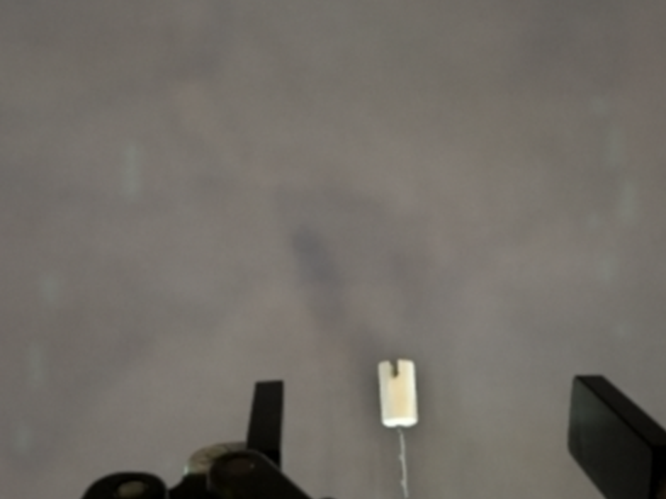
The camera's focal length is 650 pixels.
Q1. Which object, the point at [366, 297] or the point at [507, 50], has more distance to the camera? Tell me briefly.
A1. The point at [507, 50] sits farther back.

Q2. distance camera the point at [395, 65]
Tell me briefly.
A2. Around 32.2 cm.

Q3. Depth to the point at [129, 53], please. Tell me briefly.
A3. About 31.8 cm.

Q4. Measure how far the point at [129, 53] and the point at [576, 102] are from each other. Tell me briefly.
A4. Around 21.9 cm, point to point.

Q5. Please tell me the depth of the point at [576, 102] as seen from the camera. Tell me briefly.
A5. Roughly 31.9 cm.

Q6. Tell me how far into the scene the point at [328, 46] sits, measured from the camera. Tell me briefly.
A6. I'd estimate 32.5 cm.

